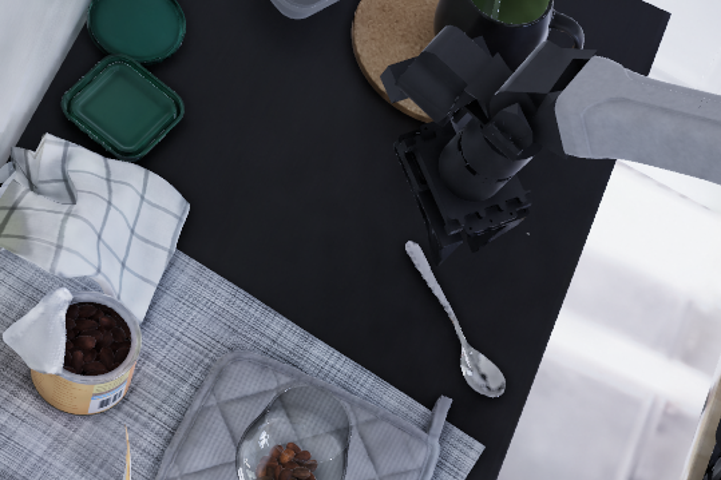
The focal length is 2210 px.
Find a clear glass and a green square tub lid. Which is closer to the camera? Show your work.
Clear glass: at (288, 479), depth ≈ 175.7 cm
Green square tub lid: at (133, 99), depth ≈ 198.1 cm
Compare the depths: 175.7 < 198.1
Answer: clear glass
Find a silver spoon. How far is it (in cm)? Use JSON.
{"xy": [475, 377], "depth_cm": 195.1}
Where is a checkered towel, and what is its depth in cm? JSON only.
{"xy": [118, 233], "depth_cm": 187.2}
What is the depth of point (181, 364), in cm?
187.9
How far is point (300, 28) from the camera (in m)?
2.072
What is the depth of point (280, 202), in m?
1.980
